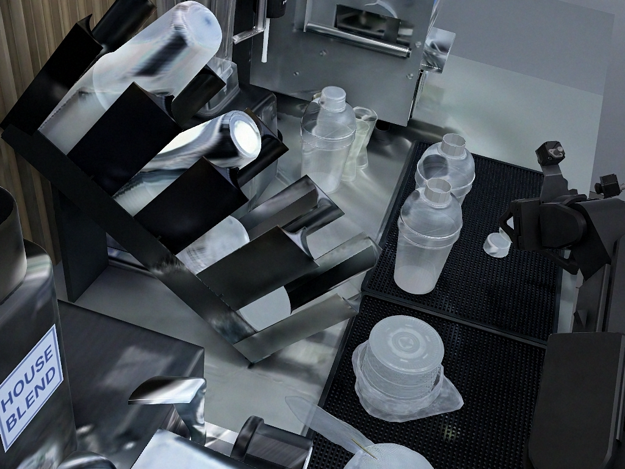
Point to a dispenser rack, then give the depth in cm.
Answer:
(94, 172), 89.7 cm

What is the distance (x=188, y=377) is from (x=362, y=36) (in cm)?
96.9

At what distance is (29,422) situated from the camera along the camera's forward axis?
43.4 cm

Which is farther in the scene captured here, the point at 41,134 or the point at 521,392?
the point at 521,392

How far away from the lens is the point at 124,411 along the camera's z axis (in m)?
0.550

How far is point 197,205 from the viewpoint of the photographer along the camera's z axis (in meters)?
0.875

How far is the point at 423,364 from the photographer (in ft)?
3.073

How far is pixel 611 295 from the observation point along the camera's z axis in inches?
32.10

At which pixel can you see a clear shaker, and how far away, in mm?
(439, 214), 1047 mm

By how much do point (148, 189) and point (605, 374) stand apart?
545mm

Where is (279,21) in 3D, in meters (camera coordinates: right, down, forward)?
(-0.060, -0.393, 1.382)

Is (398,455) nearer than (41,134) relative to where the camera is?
Yes

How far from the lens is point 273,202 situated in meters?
0.978

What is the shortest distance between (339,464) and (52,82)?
0.559 m

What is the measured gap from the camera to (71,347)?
58.8cm

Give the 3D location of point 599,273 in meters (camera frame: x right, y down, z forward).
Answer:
(0.325, 0.044, 0.853)

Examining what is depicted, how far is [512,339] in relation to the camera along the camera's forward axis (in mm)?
1112

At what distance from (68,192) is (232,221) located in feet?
0.674
